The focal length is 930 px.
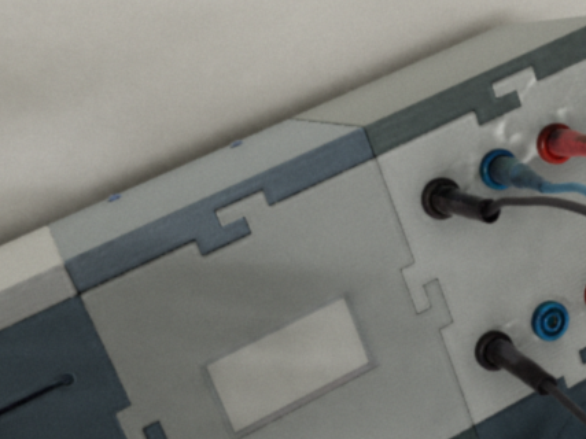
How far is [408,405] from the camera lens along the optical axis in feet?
1.014

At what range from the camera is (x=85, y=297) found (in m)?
0.270

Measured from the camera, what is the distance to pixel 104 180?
0.353 metres

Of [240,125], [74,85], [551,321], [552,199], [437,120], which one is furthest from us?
[240,125]

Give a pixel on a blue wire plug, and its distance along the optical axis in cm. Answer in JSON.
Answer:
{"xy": [513, 174], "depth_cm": 29.1}

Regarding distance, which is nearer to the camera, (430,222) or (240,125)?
(430,222)

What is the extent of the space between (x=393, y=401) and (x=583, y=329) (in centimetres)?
7.5

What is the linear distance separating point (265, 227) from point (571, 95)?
0.114 m

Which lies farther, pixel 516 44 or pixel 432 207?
pixel 516 44

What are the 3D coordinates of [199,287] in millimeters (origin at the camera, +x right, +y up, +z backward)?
(-28, -20, -281)

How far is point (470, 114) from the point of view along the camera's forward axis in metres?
0.301

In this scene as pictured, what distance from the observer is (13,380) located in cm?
26.7

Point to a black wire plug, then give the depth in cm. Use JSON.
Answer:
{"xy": [468, 206], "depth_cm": 27.5}

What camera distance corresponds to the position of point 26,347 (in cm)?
26.7

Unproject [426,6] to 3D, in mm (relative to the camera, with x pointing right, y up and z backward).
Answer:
(55, 88, -384)

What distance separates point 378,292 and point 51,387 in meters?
0.105

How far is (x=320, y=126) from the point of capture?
0.319 m

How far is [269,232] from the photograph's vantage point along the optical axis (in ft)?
0.935

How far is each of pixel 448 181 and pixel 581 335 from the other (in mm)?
78
